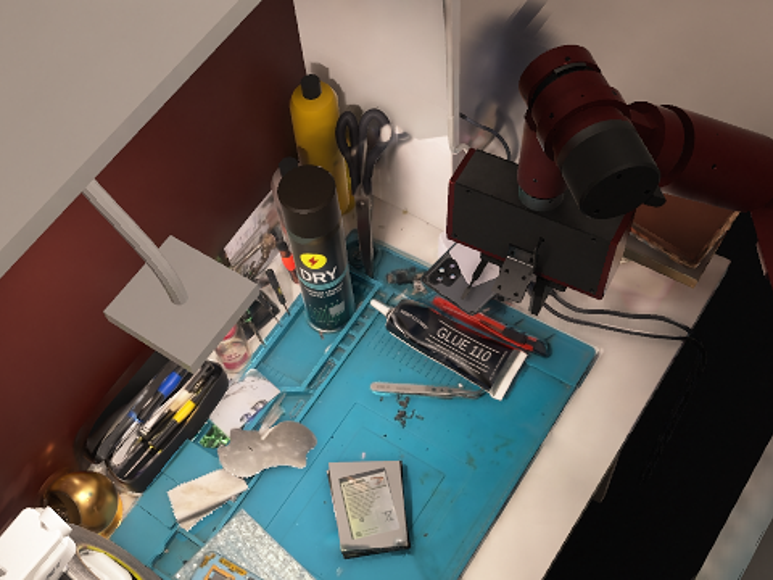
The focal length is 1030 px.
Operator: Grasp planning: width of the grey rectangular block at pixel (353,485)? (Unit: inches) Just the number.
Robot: 2.6
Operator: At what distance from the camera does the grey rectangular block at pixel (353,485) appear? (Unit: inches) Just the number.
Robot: 39.2
